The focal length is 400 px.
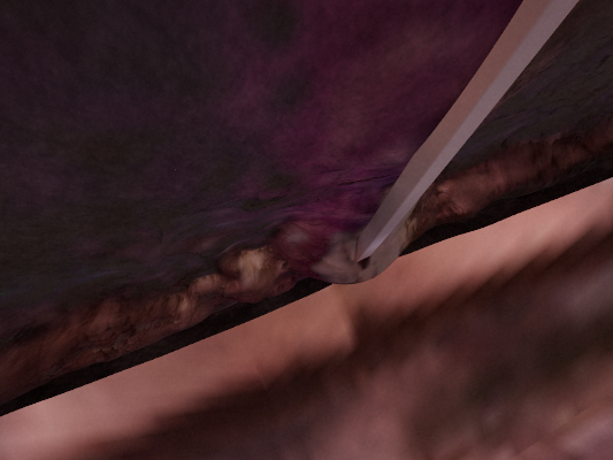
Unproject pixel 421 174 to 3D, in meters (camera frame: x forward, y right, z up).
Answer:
(0.566, 0.166, 0.079)

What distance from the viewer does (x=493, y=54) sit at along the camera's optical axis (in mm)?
380

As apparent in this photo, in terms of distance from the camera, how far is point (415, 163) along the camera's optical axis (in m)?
0.572

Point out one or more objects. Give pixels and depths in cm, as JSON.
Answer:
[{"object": "long narrow slab", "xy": [405, 193], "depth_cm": 62.8}]

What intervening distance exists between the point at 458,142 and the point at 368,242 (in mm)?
378

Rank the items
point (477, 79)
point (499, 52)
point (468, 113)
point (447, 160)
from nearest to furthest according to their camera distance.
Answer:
1. point (499, 52)
2. point (477, 79)
3. point (468, 113)
4. point (447, 160)

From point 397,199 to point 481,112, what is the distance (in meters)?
0.234

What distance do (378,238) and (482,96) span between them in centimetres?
43.6

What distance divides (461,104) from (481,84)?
0.038 m

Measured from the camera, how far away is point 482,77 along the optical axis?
1.322ft

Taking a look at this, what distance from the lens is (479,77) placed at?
0.407 m

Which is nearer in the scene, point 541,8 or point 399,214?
point 541,8

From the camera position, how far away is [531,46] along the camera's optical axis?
0.360 meters

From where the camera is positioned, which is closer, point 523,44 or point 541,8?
point 541,8

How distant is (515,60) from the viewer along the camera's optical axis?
0.371 m

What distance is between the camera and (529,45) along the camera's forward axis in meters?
0.357

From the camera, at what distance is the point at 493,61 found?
383 millimetres

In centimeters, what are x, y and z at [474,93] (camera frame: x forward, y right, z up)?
(42.1, 17.9, 14.4)
